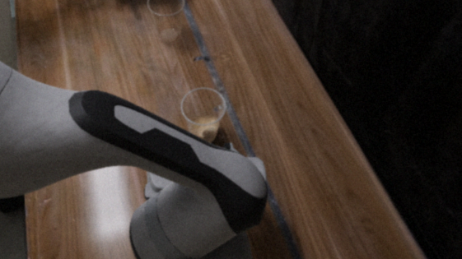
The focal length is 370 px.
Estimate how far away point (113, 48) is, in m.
1.001
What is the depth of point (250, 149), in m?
0.864
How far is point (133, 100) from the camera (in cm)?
91.1
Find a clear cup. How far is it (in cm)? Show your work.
Location: (214, 105)
Edges: (181, 104), (220, 119)
Size in the image = √((220 − 181)² + (119 − 104)²) = 42 px
Physical size ≈ 9.0 cm
Depth = focal length × physical size / size in the image = 370 × 9.0 / 42 = 79.3 cm
